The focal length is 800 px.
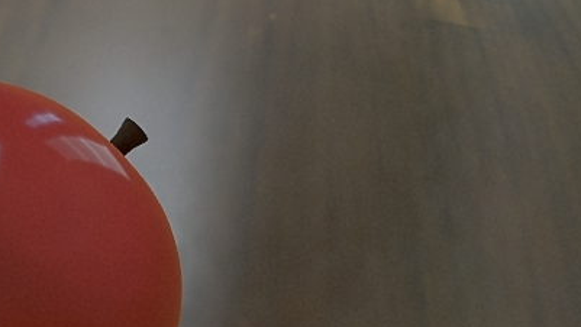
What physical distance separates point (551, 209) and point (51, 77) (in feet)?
0.396

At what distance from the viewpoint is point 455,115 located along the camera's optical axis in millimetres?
206

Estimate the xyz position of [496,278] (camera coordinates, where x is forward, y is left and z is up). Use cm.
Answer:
(17.4, -4.4, -2.5)

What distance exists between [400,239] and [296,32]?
0.224ft

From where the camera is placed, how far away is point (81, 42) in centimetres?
19.6

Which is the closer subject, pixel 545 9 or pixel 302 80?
pixel 302 80

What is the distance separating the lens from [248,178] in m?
0.178

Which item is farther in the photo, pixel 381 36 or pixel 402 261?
pixel 381 36

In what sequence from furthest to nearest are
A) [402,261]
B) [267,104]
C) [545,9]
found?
[545,9] > [267,104] > [402,261]

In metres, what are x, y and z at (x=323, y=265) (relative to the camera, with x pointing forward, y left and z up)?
(0.167, -0.007, -0.021)

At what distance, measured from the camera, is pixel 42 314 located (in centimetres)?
9.6

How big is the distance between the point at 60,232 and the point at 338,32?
0.136m

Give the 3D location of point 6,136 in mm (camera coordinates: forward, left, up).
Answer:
(100, 36, 3)

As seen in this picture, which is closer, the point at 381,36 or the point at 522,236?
the point at 522,236

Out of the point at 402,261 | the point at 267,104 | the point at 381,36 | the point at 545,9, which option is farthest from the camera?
the point at 545,9

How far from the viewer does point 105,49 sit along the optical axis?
0.196 m

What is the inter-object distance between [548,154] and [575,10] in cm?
6.6

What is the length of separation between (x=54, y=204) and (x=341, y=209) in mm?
90

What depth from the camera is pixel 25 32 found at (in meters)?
0.194

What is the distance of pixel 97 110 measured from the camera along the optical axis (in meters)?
0.182

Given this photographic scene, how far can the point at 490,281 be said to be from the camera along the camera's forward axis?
173 millimetres

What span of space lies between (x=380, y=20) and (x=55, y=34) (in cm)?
8.8

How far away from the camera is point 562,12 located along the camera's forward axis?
0.809 feet
